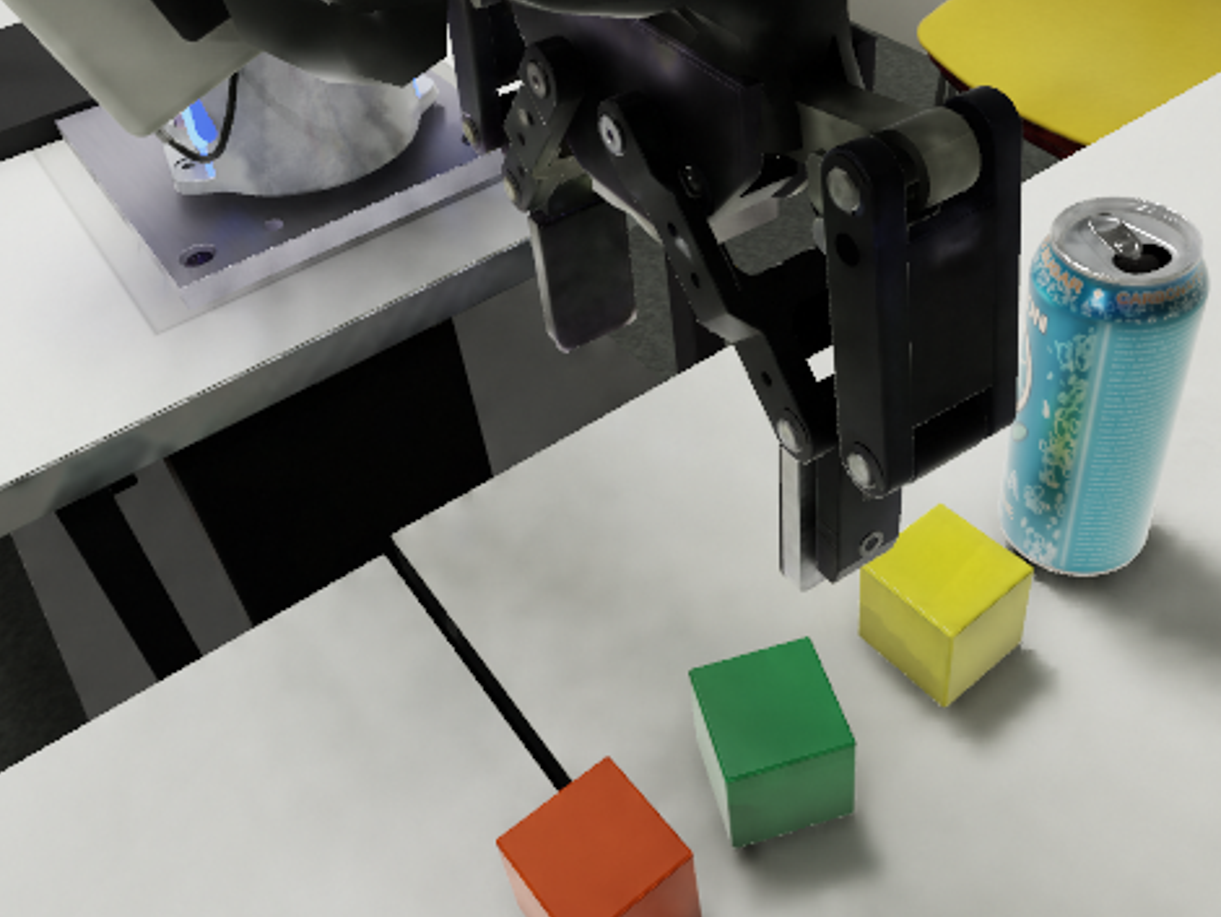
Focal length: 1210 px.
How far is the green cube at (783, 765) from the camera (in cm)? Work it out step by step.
Real size ~ 6.8 cm
Opposite edges: (749, 652), (803, 828)
Size in pixels = sqrt((803 - 749)**2 + (828 - 652)**2) = 184 px
Depth = focal length * real size / size in pixels = 1210 * 6.8 / 184 = 44.7 cm
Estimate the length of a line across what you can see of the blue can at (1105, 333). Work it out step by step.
Real size ~ 16.8 cm
Opposite edges: (1045, 568), (1140, 198)
Size in pixels = sqrt((1140 - 1045)**2 + (568 - 198)**2) = 382 px
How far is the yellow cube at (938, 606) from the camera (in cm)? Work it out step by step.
Real size ~ 6.8 cm
Opposite edges: (891, 663), (994, 540)
Size in pixels = sqrt((994 - 891)**2 + (663 - 540)**2) = 160 px
Depth = focal length * real size / size in pixels = 1210 * 6.8 / 160 = 51.4 cm
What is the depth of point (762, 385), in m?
0.202
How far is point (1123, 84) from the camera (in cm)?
131.3
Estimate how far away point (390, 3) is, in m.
0.067
